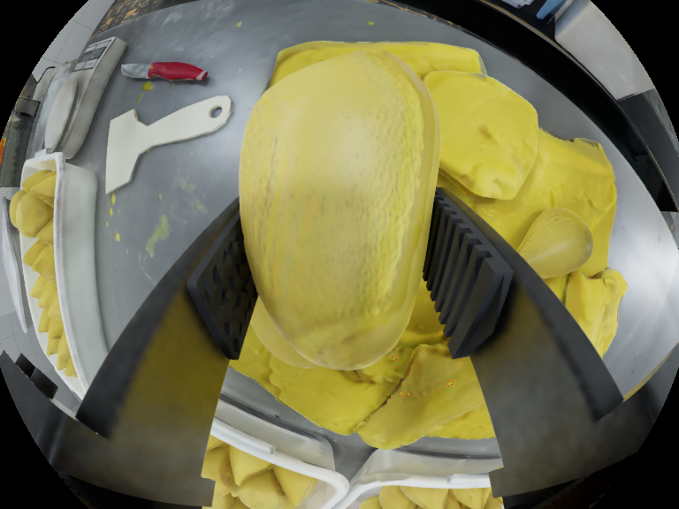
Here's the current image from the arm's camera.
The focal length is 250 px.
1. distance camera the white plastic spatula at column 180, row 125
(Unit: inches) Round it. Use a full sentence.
The white plastic spatula at column 180, row 125 lies at roughly 8 in from the camera.
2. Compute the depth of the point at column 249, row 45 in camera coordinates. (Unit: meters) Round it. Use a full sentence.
From the lens, the point at column 249, row 45 is about 0.18 m away.
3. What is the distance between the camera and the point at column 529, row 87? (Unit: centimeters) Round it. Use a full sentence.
The point at column 529, row 87 lies at roughly 15 cm from the camera.
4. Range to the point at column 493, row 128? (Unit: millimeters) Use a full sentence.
The estimated depth of the point at column 493, row 128 from the camera is 134 mm.
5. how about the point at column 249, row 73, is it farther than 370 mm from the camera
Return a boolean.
False
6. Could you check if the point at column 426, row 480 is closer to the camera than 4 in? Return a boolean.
False
